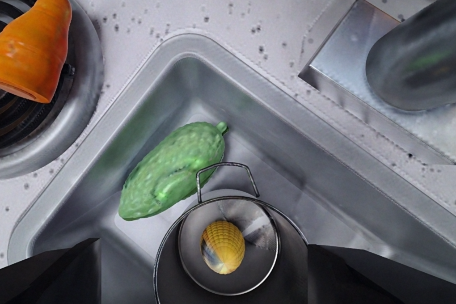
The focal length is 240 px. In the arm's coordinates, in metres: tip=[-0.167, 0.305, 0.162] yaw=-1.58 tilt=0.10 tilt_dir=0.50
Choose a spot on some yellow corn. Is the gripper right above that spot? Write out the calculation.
Yellow corn: pixel (226, 236)
Spot straight below the gripper: (209, 196)
Gap right in the image ≈ 0.013 m
Gap up in the image ≈ -0.025 m
Image right, in the arm's axes = (cos(yaw), sin(yaw)) = (cos(-1.58), sin(-1.58)) = (-0.009, -1.000)
Image up, in the arm's axes = (-sin(yaw), cos(yaw)) = (1.000, -0.009)
Move = gap right × image right + gap up × image up = 0.013 × (-0.009, -1.000) + (-0.025) × (1.000, -0.009) = (-0.025, -0.013) m
Goal = tip + move = (-0.167, 0.305) + (-0.025, -0.013) = (-0.192, 0.292) m
Length of the move = √((-0.025)² + (-0.013)²) = 0.028 m
Lined up (within 0.02 m)? 0.028 ≥ 0.02, so no
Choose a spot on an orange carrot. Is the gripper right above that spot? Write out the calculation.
Orange carrot: pixel (30, 55)
Spot straight below the gripper: (209, 196)
Gap right in the image ≈ -0.082 m
Gap up in the image ≈ 0.079 m
Image right, in the arm's axes = (cos(yaw), sin(yaw)) = (cos(-1.58), sin(-1.58)) = (-0.009, -1.000)
Image up, in the arm's axes = (-sin(yaw), cos(yaw)) = (1.000, -0.009)
Move = gap right × image right + gap up × image up = -0.082 × (-0.009, -1.000) + 0.079 × (1.000, -0.009) = (0.080, 0.081) m
Goal = tip + move = (-0.167, 0.305) + (0.080, 0.081) = (-0.087, 0.386) m
Length of the move = √(0.080² + 0.081²) = 0.114 m
Lined up (within 0.02 m)? 0.114 ≥ 0.02, so no
